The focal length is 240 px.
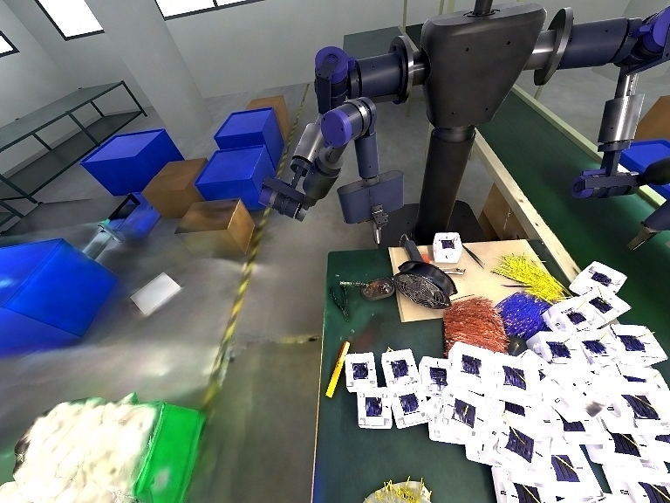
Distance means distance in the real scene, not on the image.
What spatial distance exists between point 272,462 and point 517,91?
8.713 feet

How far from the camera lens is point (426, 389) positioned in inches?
22.71

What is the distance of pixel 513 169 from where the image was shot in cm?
116.4

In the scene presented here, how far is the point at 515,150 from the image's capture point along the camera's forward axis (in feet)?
4.13

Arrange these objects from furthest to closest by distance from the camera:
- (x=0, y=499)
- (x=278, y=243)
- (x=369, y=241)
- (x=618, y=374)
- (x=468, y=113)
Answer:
1. (x=278, y=243)
2. (x=369, y=241)
3. (x=0, y=499)
4. (x=468, y=113)
5. (x=618, y=374)

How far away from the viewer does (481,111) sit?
0.77 m

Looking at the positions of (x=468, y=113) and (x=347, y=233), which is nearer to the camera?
(x=468, y=113)

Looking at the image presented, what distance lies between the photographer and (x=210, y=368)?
4.812ft

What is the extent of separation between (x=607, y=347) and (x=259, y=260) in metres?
1.89

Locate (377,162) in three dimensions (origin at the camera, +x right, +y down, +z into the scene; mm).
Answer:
(92, -192, 521)

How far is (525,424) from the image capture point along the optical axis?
45.3 centimetres

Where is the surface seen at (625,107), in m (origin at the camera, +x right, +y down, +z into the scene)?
(0.863, -0.427, 0.716)

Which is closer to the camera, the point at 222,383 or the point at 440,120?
the point at 440,120

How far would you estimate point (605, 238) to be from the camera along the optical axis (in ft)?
2.81

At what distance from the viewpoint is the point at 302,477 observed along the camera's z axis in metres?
1.10

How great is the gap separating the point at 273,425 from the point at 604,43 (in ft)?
6.17

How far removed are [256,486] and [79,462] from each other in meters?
0.70
